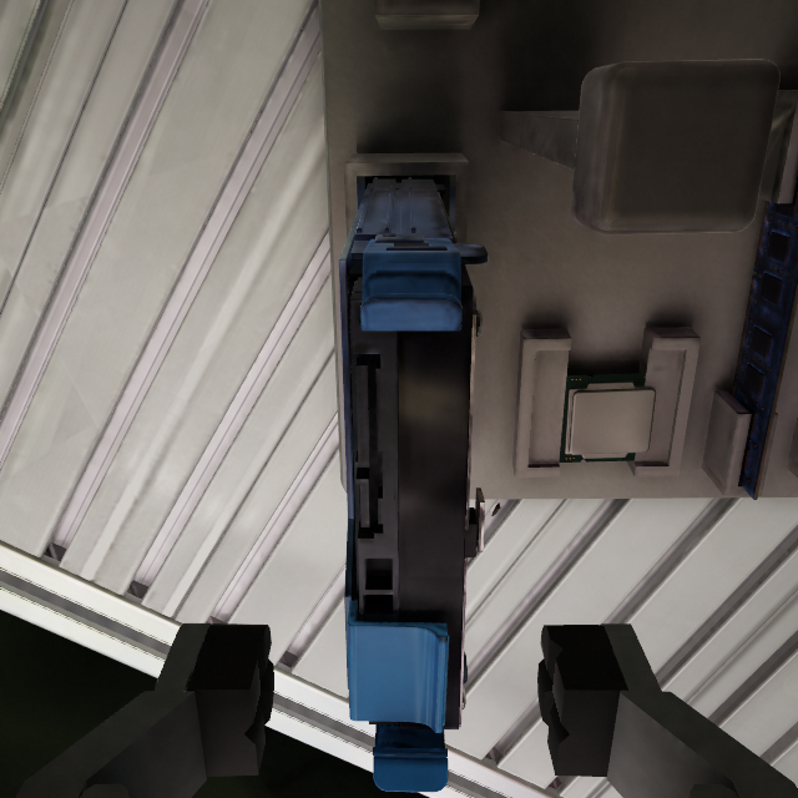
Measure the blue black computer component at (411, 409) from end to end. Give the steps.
Physical span ~ 16.0 cm
Edge pixels: (406, 791), (415, 179)
Span in pixels = sqrt((415 - 406)**2 + (791 - 179)**2) = 612 px
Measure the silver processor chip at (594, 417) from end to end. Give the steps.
Physical span ~ 3.4 cm
Edge pixels: (563, 417), (653, 417)
Span in pixels = 653 - 563 = 90 px
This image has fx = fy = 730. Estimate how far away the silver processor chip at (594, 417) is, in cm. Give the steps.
Distance from the camera = focal length * physical span / span in pixels = 730 * 3.4 / 90 = 27.6 cm
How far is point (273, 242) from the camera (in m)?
0.277
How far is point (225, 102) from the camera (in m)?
0.258
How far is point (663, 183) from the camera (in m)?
0.126
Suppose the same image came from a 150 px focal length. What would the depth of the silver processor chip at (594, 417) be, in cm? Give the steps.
Distance from the camera = focal length * physical span / span in pixels = 150 * 3.4 / 90 = 5.7 cm
